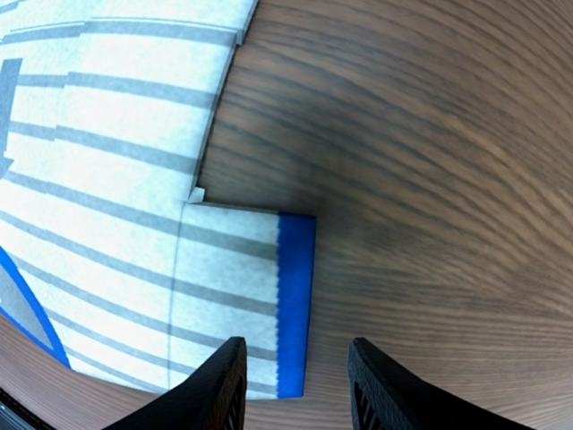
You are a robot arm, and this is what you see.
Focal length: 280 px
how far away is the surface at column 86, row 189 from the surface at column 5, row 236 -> approximately 86 millimeters
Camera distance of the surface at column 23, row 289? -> approximately 119 millimeters
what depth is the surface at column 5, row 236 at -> approximately 111 millimeters
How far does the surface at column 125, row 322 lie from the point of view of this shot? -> approximately 120 millimeters
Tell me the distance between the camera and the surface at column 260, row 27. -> approximately 95 millimeters
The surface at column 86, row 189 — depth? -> approximately 105 millimeters
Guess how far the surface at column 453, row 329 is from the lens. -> approximately 126 millimeters
